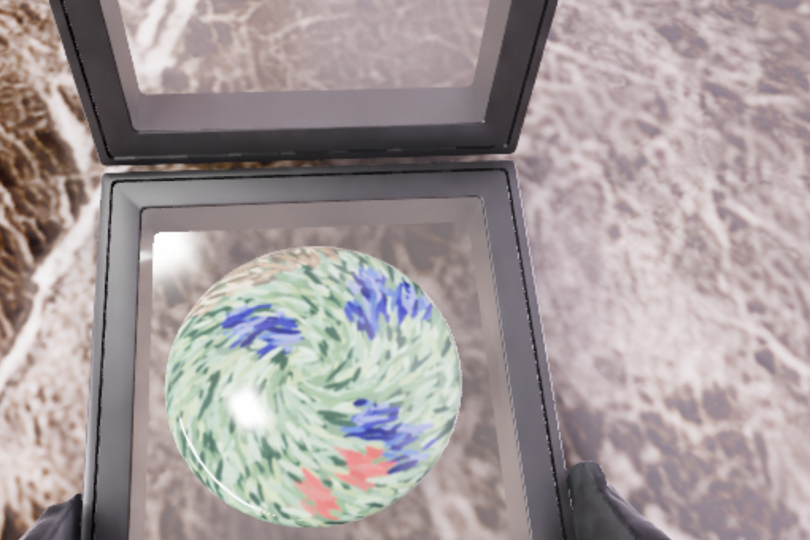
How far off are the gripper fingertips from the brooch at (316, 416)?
About 0.017 meters.
